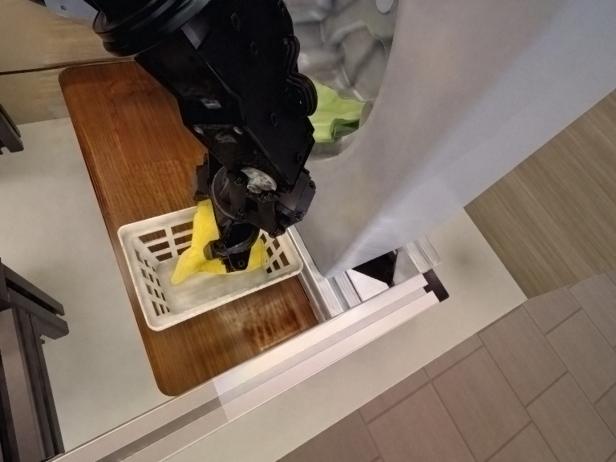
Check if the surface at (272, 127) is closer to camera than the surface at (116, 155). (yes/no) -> Yes
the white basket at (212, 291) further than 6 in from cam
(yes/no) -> Yes
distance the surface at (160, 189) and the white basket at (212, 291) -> Straight line: 5.5 in.
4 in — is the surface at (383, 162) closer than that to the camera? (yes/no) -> No
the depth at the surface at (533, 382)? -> Somewhere near 54.2 in.
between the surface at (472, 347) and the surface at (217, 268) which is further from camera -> The surface at (472, 347) lies farther out.
